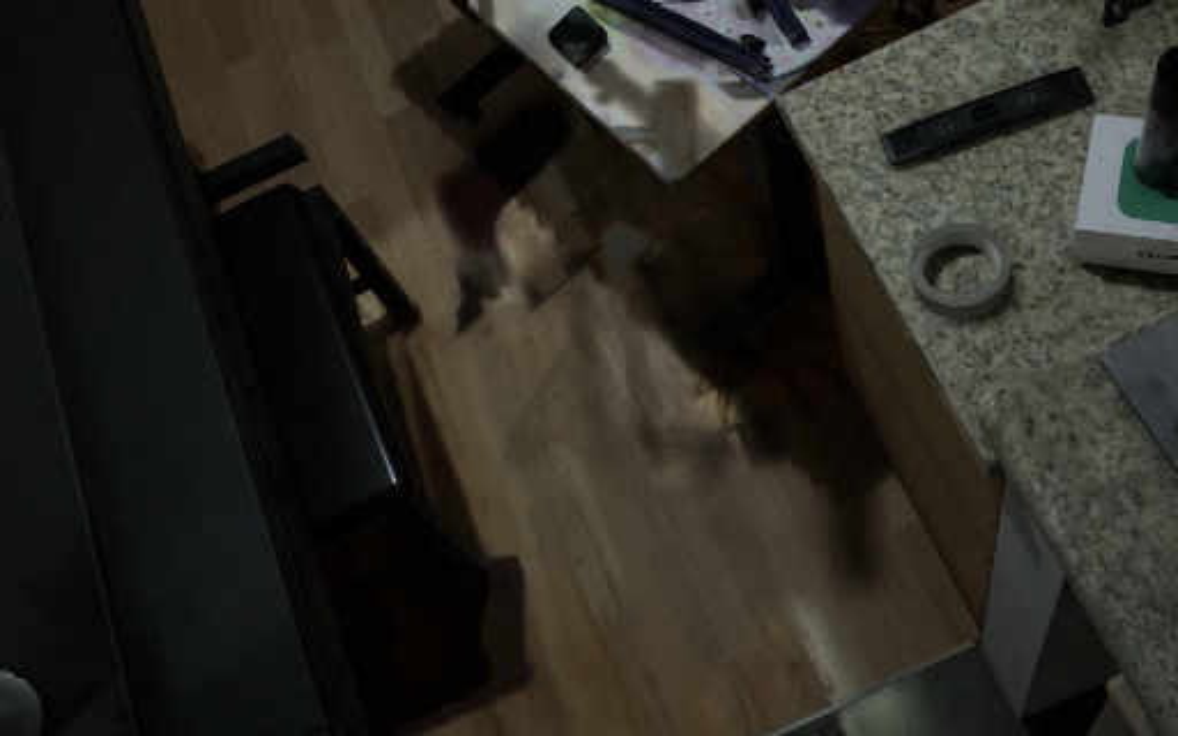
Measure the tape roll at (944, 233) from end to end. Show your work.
Actual size ≈ 9.8 cm
Edges: (911, 271), (1010, 271)
Size in pixels = 1010 − 911 = 99 px
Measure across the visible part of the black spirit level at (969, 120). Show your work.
Actual size ≈ 22.8 cm
Edges: (883, 151), (1086, 80)
Size in pixels = √((1086 − 883)² + (151 − 80)²) = 215 px
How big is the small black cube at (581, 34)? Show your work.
Actual size ≈ 6.3 cm
Edges: (561, 55), (595, 21)
Size in pixels = √((595 − 561)² + (55 − 21)²) = 48 px
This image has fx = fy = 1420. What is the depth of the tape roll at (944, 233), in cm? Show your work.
Distance from the camera = focal length × actual size ÷ size in pixels = 1420 × 9.8 ÷ 99 = 140.6 cm
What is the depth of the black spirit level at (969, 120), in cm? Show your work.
Distance from the camera = focal length × actual size ÷ size in pixels = 1420 × 22.8 ÷ 215 = 150.6 cm
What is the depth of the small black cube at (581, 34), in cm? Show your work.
Distance from the camera = focal length × actual size ÷ size in pixels = 1420 × 6.3 ÷ 48 = 186.4 cm
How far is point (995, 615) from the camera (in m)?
1.90
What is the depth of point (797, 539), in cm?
228.8
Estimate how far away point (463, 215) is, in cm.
267.7
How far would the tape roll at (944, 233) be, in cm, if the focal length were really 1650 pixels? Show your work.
Distance from the camera = focal length × actual size ÷ size in pixels = 1650 × 9.8 ÷ 99 = 163.3 cm
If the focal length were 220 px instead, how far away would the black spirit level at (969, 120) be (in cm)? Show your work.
Distance from the camera = focal length × actual size ÷ size in pixels = 220 × 22.8 ÷ 215 = 23.3 cm
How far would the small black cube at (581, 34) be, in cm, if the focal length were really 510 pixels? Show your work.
Distance from the camera = focal length × actual size ÷ size in pixels = 510 × 6.3 ÷ 48 = 66.9 cm
